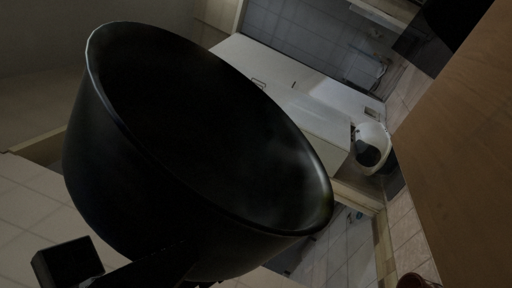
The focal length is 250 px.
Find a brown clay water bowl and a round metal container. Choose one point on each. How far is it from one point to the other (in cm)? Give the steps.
Brown clay water bowl: pixel (412, 286), depth ≈ 118.5 cm
Round metal container: pixel (222, 155), depth ≈ 18.4 cm
Difference across the image ≈ 86.8 cm
Depth difference = 118.5 − 18.4 = 100.1 cm
Total distance = √(difference across the image² + depth difference²) = √(86.8² + 100.1²) = 132.5 cm
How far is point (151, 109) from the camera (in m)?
0.151
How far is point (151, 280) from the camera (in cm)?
7.8
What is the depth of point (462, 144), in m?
0.306
